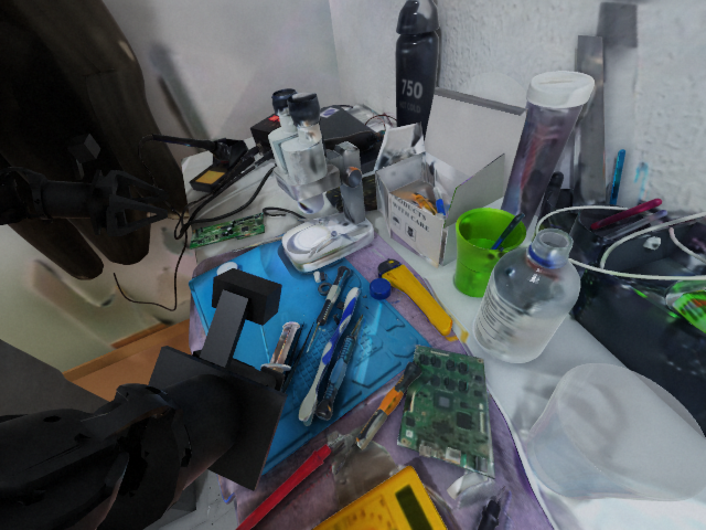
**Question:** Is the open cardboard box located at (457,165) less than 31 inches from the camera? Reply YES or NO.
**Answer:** YES.

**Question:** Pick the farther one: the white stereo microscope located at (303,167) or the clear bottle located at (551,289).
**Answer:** white stereo microscope

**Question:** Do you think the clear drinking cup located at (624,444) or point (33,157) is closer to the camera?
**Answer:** clear drinking cup located at (624,444)

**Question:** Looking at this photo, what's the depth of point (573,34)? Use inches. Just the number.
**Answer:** 14.4

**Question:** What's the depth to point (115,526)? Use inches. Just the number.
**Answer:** 5.7

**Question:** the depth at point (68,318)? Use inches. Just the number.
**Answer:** 44.1

